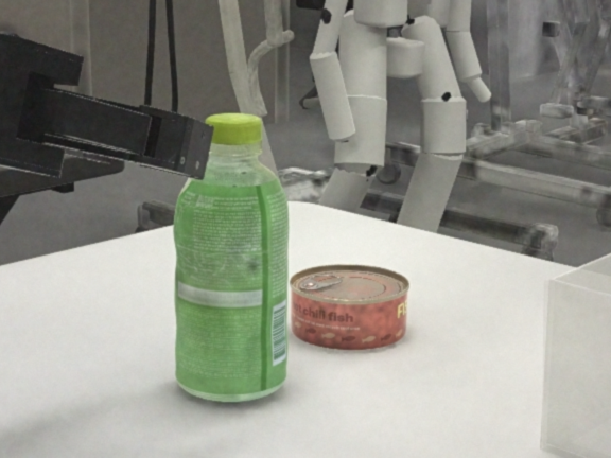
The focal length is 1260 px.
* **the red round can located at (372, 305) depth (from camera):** 30.0 inches
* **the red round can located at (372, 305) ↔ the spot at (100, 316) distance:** 7.3 inches
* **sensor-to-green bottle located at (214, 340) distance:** 26.5 inches
